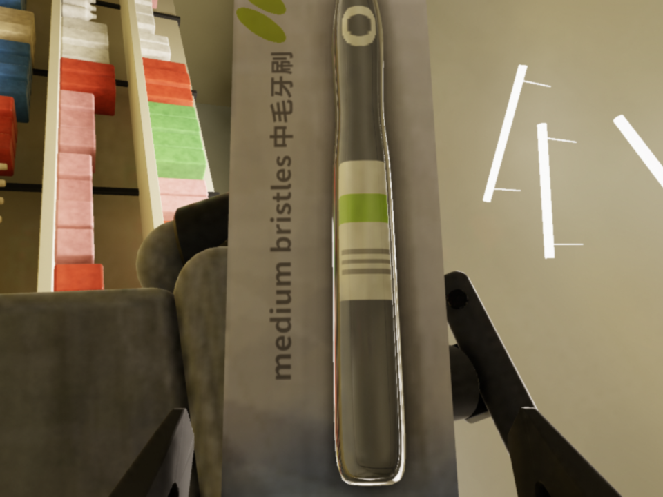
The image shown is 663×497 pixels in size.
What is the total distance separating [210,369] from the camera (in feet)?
0.852

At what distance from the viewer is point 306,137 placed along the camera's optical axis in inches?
5.09

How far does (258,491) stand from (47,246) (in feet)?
6.190

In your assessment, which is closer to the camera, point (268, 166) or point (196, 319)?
point (268, 166)

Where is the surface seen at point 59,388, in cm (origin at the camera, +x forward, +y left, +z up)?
(24.4, 14.1, -7.3)

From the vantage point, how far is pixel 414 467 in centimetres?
11.3

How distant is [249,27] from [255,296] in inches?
3.01

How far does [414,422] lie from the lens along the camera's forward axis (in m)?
0.116

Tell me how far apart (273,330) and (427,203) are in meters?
0.051

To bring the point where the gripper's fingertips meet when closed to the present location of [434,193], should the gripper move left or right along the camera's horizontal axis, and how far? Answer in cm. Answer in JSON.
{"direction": "right", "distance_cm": 2.2}

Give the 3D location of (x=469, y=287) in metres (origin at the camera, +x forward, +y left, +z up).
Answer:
(0.424, -0.120, -0.034)

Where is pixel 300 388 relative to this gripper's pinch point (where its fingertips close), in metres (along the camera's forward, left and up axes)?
(0.001, 0.013, 0.007)

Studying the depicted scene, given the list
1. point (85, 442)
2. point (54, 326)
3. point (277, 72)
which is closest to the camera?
point (277, 72)

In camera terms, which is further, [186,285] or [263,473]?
[186,285]

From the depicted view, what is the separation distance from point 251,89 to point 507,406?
32.9cm

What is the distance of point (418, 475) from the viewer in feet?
0.371

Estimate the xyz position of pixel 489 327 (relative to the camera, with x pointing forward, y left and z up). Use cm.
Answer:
(40.3, -13.0, -6.5)

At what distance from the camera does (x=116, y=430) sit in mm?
243

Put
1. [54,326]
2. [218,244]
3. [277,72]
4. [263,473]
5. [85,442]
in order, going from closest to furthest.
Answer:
[263,473] → [277,72] → [85,442] → [54,326] → [218,244]

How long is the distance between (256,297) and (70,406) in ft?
0.591

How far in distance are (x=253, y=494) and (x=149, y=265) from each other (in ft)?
0.985

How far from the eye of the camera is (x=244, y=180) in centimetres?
12.6

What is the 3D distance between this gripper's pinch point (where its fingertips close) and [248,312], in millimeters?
36

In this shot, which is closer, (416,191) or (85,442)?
(416,191)

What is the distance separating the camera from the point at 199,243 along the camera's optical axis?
14.57 inches

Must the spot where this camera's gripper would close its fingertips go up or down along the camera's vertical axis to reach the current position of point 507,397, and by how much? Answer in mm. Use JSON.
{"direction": "down", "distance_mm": 73}

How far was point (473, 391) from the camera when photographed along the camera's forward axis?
1.224 ft
